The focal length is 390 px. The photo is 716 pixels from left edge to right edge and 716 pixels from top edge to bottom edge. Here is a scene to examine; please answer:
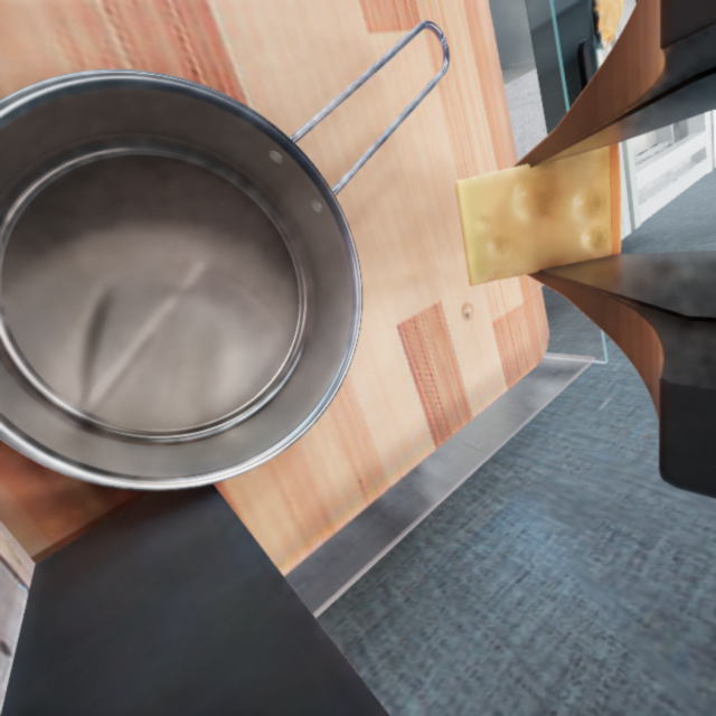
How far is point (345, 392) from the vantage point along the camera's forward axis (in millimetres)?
161

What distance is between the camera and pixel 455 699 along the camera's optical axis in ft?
0.50

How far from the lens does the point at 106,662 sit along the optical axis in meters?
0.07

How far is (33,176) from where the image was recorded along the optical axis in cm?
9.8

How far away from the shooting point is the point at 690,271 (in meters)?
0.11

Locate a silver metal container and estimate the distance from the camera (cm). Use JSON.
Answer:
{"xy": [129, 344], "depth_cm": 11.4}

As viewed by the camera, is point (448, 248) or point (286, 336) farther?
point (448, 248)

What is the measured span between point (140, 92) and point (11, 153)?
31 millimetres

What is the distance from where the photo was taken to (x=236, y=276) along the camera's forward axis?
0.13 meters

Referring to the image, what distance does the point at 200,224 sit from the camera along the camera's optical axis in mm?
122

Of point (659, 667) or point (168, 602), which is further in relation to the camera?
point (659, 667)

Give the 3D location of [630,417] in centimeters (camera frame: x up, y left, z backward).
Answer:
(-4.0, -18.3, -26.4)

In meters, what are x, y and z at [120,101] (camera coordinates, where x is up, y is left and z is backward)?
(0.059, 0.055, -0.091)

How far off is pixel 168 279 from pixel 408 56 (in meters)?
0.14

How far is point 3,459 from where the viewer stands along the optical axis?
0.334 ft

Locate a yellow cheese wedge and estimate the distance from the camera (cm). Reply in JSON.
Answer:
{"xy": [538, 204], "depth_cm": 14.1}

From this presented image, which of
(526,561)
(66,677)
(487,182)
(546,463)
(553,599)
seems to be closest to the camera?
(66,677)

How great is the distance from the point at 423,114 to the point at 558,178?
68 mm

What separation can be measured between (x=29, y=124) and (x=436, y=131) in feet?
0.49
